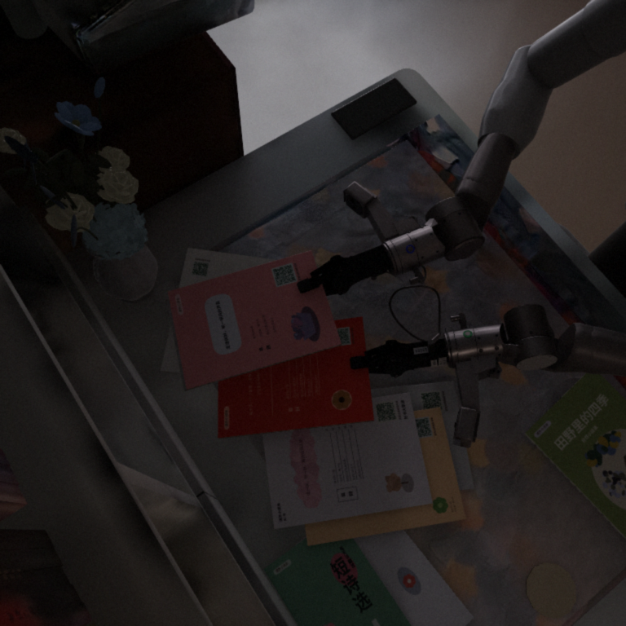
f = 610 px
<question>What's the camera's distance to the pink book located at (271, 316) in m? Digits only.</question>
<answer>0.932</answer>
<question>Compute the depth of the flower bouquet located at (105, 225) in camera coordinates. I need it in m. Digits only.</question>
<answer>0.816</answer>
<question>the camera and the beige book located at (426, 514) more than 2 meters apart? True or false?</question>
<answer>false</answer>
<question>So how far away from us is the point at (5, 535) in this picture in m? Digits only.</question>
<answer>0.299</answer>
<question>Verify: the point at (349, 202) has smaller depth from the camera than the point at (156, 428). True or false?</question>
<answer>false</answer>
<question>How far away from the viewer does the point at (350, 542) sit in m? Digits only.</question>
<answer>0.900</answer>
